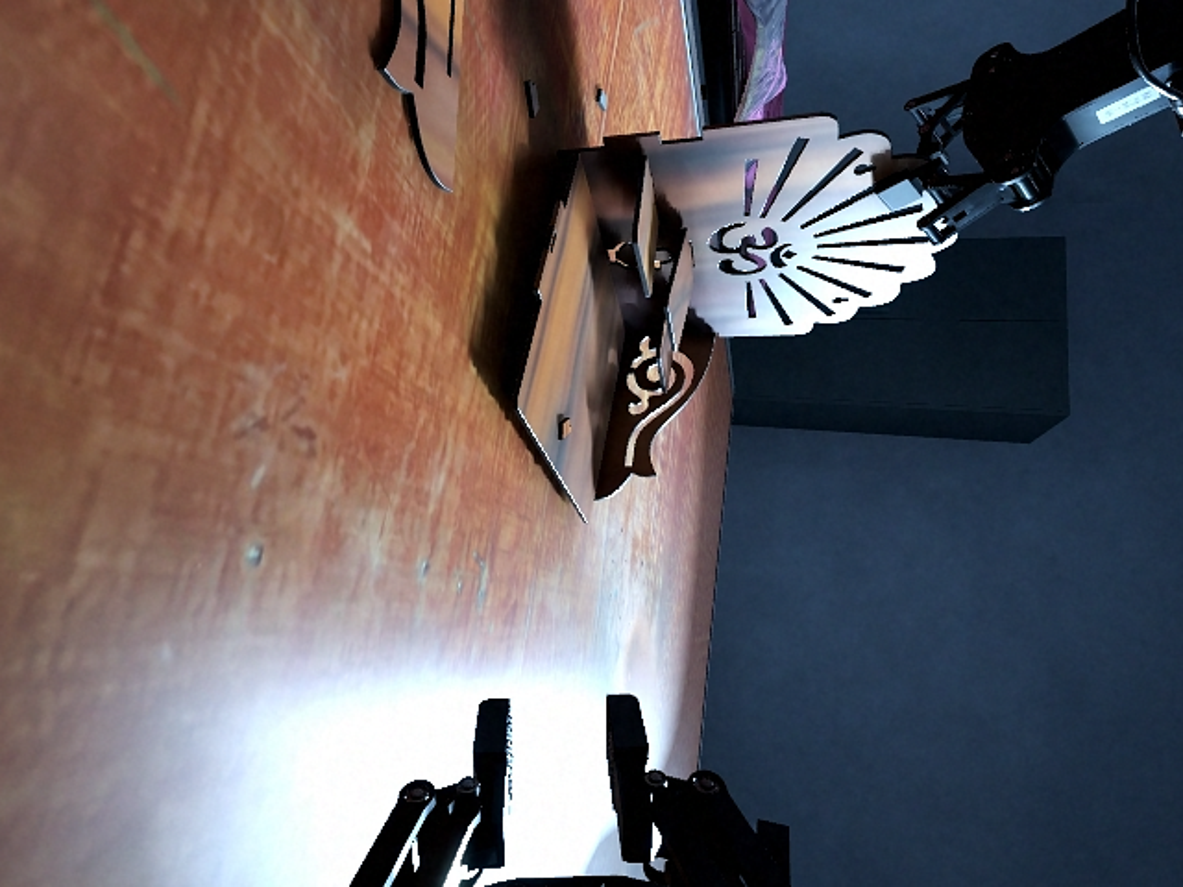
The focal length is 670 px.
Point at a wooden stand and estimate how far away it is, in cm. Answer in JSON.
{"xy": [568, 337], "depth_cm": 39.7}
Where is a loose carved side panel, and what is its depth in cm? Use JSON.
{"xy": [433, 121], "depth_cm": 25.6}
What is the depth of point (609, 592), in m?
0.62
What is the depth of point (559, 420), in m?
0.39
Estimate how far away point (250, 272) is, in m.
0.18
